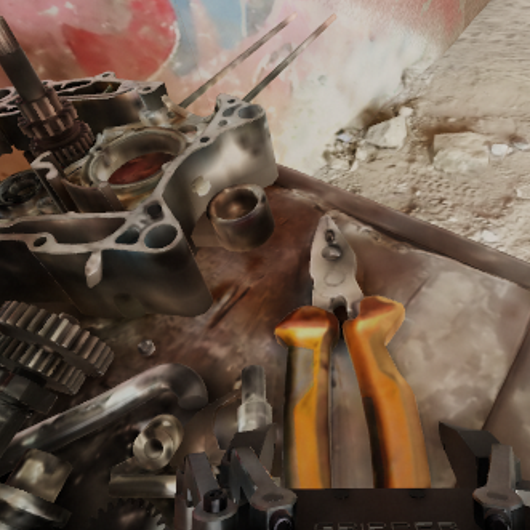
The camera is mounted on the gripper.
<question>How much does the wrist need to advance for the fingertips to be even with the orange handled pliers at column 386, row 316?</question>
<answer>2.6 centimetres</answer>
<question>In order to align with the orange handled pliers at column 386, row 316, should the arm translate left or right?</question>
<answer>right</answer>
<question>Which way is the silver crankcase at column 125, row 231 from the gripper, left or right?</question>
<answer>left</answer>
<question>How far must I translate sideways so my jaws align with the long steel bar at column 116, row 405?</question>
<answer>11.9 centimetres left</answer>
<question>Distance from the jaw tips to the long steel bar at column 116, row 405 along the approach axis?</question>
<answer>1.7 centimetres</answer>
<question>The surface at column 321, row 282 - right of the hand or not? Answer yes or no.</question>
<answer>no</answer>
